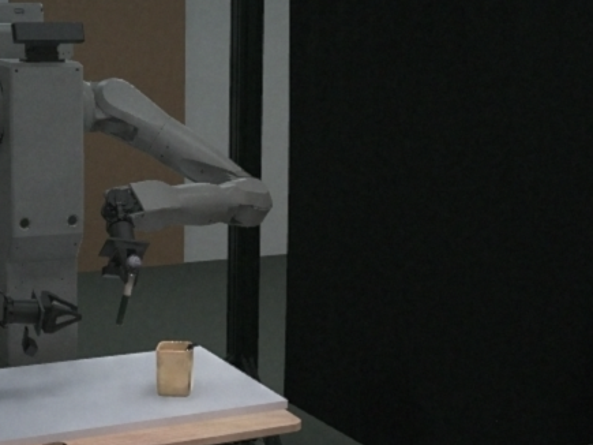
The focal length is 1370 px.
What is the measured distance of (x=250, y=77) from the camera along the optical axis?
14.786ft

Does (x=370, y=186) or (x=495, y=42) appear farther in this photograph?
(x=370, y=186)

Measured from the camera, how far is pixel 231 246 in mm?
4641

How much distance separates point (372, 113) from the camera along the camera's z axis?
14.889 ft

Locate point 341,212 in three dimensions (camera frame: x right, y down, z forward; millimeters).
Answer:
(157, -36, 4776)

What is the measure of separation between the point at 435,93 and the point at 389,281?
71.2 centimetres

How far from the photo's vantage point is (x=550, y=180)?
3.768 m

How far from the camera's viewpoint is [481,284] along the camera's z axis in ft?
13.488

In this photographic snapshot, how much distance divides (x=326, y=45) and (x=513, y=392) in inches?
58.53

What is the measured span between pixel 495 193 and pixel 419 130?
1.430ft

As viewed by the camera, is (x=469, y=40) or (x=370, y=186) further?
(x=370, y=186)

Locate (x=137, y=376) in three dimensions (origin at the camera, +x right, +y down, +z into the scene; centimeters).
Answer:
(-37.8, 36.4, 325.0)

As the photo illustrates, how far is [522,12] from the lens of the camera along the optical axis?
378.7 cm

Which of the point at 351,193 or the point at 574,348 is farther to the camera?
the point at 351,193

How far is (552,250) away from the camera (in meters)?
3.757

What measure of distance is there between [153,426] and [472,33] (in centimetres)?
168.2

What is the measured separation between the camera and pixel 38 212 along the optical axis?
10.959ft
